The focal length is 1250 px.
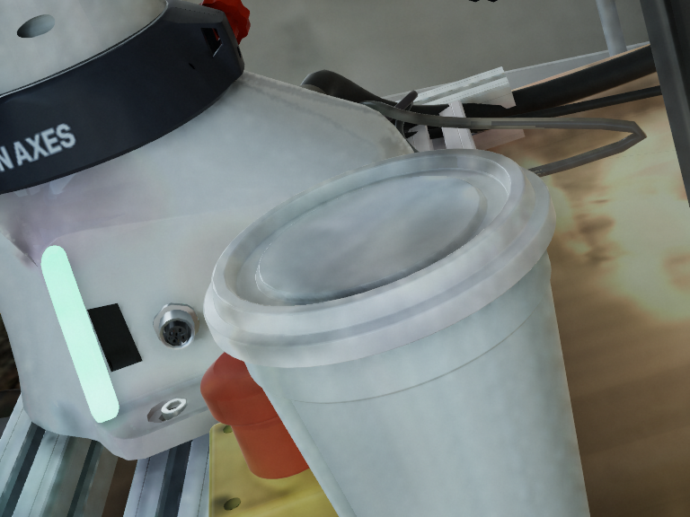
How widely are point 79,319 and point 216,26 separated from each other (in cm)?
12.6

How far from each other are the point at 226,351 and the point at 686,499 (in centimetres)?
19.3

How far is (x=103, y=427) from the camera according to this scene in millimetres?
485

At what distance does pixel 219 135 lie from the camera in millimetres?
477

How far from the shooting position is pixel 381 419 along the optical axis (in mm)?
293

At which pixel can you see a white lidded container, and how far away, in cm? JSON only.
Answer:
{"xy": [424, 343], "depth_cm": 28.2}

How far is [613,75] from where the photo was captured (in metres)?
0.745

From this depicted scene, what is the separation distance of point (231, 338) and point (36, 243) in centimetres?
19.4

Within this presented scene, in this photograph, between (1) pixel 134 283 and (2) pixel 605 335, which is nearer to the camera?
(1) pixel 134 283

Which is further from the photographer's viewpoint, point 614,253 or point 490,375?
point 614,253

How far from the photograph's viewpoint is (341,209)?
333 millimetres

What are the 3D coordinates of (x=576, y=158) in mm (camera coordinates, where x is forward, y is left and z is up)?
(610, -113, 49)

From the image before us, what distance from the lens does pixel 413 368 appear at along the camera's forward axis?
28.5 cm

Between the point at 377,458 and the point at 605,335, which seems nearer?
the point at 377,458

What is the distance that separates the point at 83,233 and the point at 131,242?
0.018 metres

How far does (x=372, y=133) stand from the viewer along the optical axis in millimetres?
508

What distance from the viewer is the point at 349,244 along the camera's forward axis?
0.310 meters

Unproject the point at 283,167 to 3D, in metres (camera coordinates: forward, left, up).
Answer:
(0.476, 0.024, 0.035)
